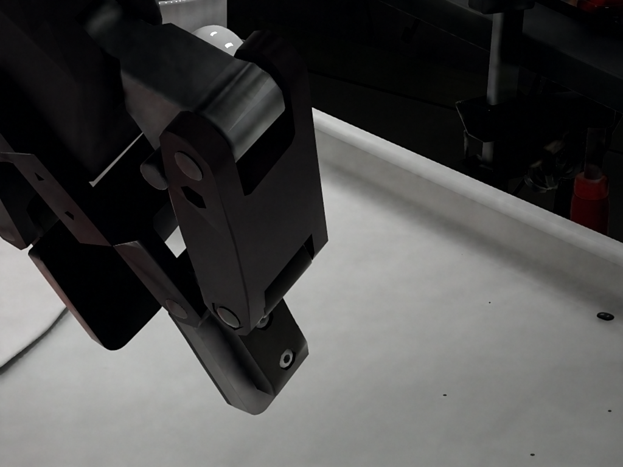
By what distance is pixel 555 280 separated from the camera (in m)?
0.556

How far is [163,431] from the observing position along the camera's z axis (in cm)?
45.4

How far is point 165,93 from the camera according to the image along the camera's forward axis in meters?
0.209

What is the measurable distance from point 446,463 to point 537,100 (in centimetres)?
30.9

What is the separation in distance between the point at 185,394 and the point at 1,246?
5.35 inches

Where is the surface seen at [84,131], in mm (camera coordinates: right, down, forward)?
(-39, -17, 227)

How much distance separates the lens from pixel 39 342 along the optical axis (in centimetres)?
50.4

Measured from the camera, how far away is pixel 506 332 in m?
0.521

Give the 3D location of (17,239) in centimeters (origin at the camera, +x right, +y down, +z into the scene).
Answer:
(-6.5, 0.1, 29.4)

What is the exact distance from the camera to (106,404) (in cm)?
46.8

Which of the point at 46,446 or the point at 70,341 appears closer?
the point at 46,446

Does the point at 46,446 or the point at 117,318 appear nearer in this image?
the point at 117,318

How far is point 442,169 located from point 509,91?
4.06 inches

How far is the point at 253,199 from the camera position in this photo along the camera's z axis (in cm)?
21.9

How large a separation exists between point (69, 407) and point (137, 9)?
271 mm

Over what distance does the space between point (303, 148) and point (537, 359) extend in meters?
0.298

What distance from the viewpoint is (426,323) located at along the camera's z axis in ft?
1.727

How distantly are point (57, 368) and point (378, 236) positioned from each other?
0.559 feet

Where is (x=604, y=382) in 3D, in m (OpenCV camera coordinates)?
(0.108, 0.055, 0.490)

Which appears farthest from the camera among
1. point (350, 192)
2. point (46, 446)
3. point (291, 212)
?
point (350, 192)

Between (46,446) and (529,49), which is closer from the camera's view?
(46,446)

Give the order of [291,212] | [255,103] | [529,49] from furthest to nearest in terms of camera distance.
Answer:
[529,49] > [291,212] > [255,103]

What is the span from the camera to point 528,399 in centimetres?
47.9
